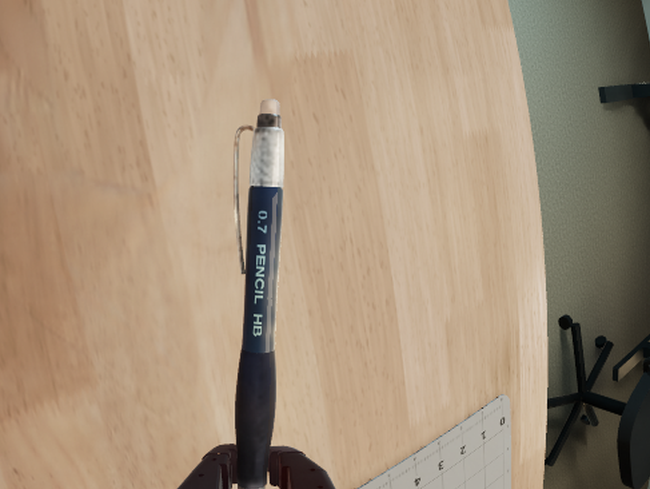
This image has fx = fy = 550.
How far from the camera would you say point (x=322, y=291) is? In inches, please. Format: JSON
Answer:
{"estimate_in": 12.9}
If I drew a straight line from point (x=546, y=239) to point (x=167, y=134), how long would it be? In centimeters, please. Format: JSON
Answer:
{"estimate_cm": 189.9}
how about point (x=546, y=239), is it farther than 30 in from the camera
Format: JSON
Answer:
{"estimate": true}
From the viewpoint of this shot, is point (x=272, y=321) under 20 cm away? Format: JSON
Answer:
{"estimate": true}
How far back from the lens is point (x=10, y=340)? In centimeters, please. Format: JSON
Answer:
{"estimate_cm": 23.0}
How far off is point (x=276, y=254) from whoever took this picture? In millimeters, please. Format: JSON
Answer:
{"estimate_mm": 161}
